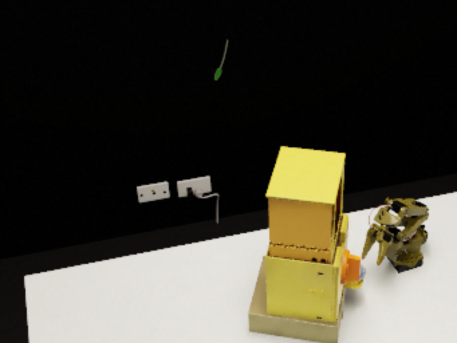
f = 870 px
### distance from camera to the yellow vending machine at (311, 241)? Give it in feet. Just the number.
7

